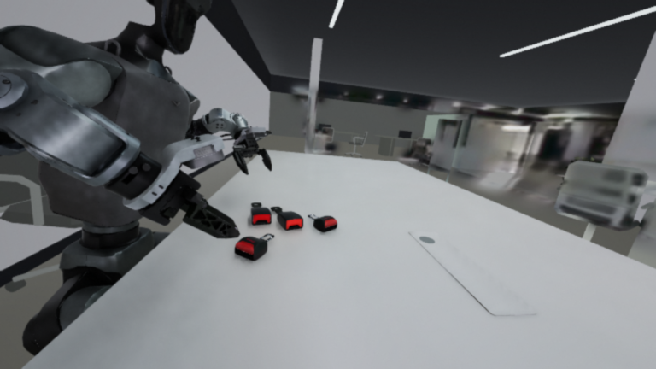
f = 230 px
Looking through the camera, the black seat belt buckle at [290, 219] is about 0.584 meters away.
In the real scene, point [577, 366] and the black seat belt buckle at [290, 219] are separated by 0.529 meters, point to point.
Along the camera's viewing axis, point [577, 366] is 0.305 meters out.
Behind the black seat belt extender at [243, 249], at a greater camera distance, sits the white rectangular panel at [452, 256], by 0.094 meters.
